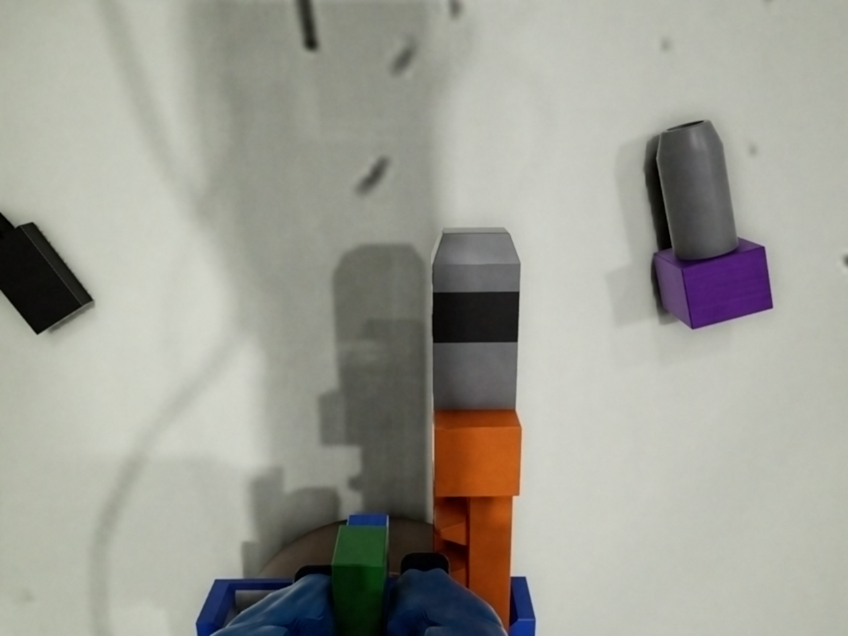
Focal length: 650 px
For the fingers to point straight at the bushing @ (694,277), how much horizontal and vertical travel is needed, in millimeters? Just the number. Use signs: + is right and down. Answer: (69, -71)
Is the wedge @ (44,286) at a distance of less than 50 millimeters from the tips of the gripper fingers? (yes/no) Answer: no
How far should the end effector advance along its axis to be level with the bushing @ (694,277), in millimeters? Just the number. Answer: 15
